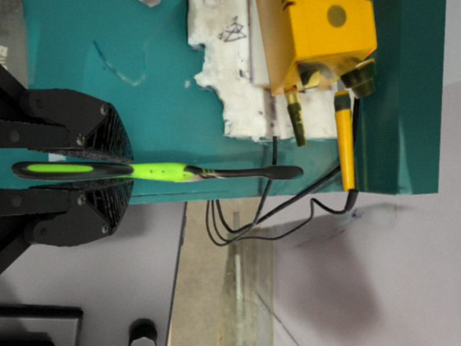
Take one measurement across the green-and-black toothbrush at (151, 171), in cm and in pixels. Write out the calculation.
True span ≈ 18.7 cm
Edge pixels: (12, 170), (303, 173)
Span in pixels = √((303 - 12)² + (173 - 170)²) = 291 px
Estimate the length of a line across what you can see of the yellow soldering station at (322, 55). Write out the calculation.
True span ≈ 7.0 cm
Edge pixels: (265, 61), (372, 51)
Span in pixels = √((372 - 265)² + (61 - 51)²) = 107 px
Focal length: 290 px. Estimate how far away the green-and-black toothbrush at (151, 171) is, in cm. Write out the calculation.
Depth = focal length × true span / span in pixels = 290 × 18.7 / 291 = 18.6 cm
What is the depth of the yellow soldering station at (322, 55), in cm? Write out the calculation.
Depth = focal length × true span / span in pixels = 290 × 7.0 / 107 = 19.0 cm
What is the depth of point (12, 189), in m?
0.092
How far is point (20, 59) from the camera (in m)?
0.190
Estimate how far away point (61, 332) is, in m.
0.522
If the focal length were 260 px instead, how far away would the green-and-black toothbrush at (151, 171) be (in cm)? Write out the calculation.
Depth = focal length × true span / span in pixels = 260 × 18.7 / 291 = 16.7 cm
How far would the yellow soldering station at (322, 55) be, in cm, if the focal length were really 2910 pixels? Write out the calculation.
Depth = focal length × true span / span in pixels = 2910 × 7.0 / 107 = 190.4 cm
